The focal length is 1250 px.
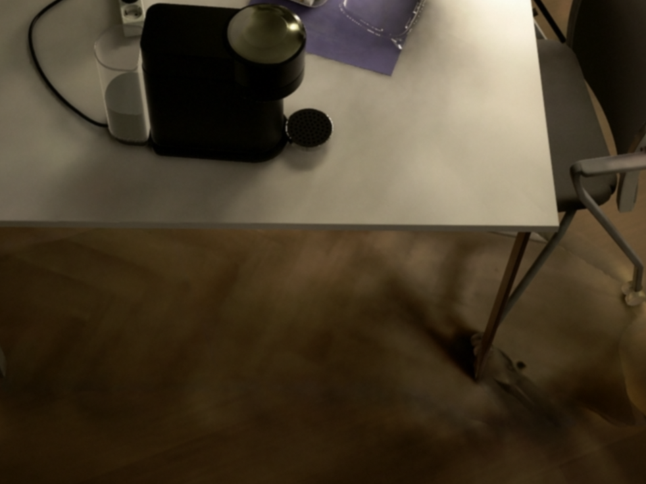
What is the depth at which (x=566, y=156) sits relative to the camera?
269.5 cm

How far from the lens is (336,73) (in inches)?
97.11

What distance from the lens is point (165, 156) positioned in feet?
7.71

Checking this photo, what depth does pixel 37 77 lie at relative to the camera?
243.4 centimetres

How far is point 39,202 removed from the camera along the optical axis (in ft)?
7.52

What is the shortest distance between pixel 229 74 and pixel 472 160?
1.698 ft

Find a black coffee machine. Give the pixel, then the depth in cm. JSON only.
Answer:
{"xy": [220, 62], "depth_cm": 211.2}

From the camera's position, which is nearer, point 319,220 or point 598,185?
point 319,220

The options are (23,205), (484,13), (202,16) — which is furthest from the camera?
(484,13)

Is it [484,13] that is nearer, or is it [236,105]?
[236,105]

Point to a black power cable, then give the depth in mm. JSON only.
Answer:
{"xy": [48, 83], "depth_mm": 2419}

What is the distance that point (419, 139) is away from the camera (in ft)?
7.85

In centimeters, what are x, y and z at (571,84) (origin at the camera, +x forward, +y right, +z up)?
(279.3, 55.8, 35.3)

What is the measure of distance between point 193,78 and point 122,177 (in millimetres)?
278

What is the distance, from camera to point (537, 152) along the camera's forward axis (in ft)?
7.83

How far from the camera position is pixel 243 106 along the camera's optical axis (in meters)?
2.22

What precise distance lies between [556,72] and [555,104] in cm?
9.2

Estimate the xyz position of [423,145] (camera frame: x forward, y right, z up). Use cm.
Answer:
(238.6, 19.3, 18.4)

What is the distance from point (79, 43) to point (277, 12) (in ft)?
1.76
